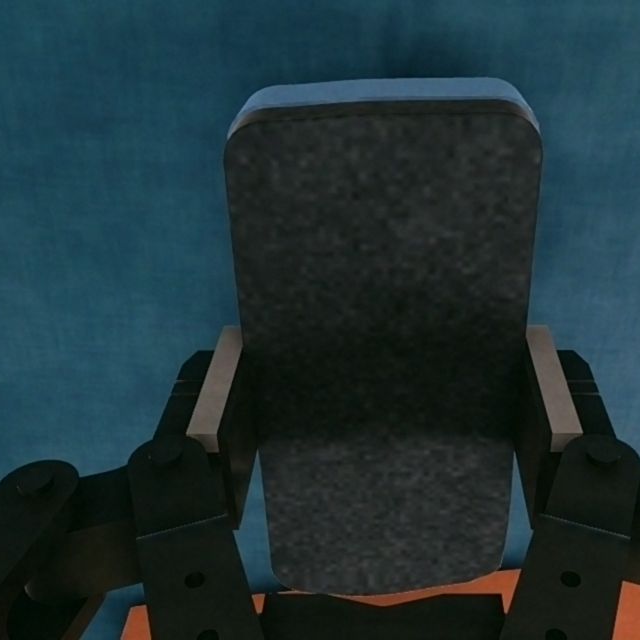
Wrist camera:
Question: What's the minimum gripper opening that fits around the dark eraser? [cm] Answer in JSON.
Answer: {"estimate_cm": 5.3}

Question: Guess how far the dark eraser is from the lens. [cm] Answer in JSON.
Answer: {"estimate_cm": 14.9}

